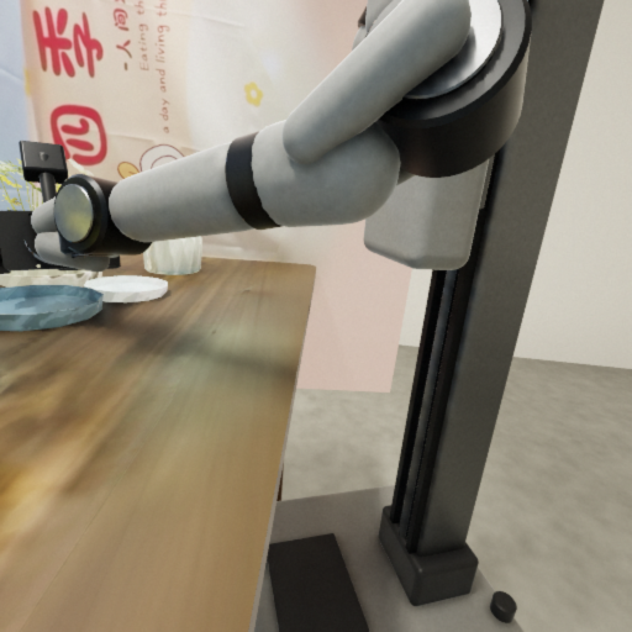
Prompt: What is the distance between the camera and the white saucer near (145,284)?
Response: 61 centimeters

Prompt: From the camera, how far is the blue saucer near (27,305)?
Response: 47 centimeters

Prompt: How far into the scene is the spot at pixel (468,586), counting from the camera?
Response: 71 centimeters

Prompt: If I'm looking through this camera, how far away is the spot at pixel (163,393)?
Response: 31 centimeters

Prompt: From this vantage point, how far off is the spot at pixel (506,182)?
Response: 50 centimeters

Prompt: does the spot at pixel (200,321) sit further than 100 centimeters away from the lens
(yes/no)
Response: no

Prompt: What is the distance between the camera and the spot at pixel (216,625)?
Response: 15 centimeters

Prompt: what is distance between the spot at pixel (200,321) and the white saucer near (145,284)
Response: 20 centimeters

